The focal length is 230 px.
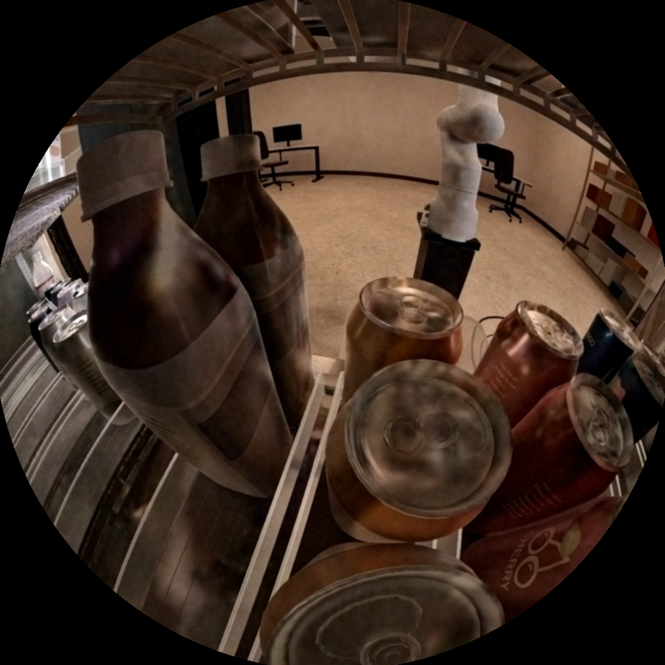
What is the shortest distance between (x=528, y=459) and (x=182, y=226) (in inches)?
6.36

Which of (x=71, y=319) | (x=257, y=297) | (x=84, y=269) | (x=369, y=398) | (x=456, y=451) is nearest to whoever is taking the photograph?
(x=456, y=451)

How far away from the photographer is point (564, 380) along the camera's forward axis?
8.1cm

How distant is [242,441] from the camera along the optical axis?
83 mm

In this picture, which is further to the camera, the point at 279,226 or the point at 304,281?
the point at 304,281

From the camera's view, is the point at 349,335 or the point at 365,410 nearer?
the point at 365,410

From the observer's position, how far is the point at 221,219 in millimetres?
87

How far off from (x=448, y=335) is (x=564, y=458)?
3.04 inches

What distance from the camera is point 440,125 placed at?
39.7 centimetres

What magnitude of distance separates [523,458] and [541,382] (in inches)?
1.66

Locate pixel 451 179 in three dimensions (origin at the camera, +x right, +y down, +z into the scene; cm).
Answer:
(29.9, -38.4, 44.5)

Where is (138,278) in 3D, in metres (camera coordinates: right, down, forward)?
(-0.049, -0.013, 0.043)

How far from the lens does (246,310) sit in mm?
82

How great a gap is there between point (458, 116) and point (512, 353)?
1.839 ft

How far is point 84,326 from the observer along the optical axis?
0.119 metres

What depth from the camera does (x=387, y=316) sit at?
10.7cm

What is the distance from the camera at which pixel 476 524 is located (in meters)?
0.094
